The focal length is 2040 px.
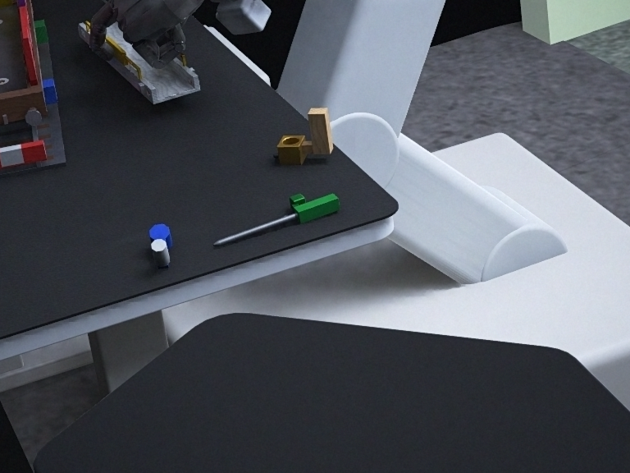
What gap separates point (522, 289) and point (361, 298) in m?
0.214

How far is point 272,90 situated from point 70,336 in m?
0.493

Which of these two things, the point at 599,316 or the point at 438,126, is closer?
the point at 599,316

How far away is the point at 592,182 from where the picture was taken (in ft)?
11.328

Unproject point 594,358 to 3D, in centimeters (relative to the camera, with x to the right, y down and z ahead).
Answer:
(34.4, 15.0, 252.0)

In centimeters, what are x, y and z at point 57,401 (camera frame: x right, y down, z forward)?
(-38.6, 24.6, 305.3)

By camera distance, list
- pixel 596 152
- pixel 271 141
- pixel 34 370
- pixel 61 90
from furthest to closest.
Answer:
1. pixel 596 152
2. pixel 34 370
3. pixel 61 90
4. pixel 271 141

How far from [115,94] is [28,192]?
0.242 meters

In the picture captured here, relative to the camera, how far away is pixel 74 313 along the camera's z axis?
6.172 ft

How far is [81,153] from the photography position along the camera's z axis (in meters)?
2.195

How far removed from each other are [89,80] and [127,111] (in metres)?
0.115

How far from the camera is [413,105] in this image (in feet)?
12.557

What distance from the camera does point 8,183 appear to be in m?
2.151

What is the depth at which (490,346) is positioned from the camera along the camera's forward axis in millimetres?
1667

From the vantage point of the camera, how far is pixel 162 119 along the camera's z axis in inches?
88.40

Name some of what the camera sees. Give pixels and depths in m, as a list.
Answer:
- green block (310, 208): 1.976 m

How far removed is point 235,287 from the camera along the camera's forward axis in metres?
2.783

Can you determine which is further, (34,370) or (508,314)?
(34,370)
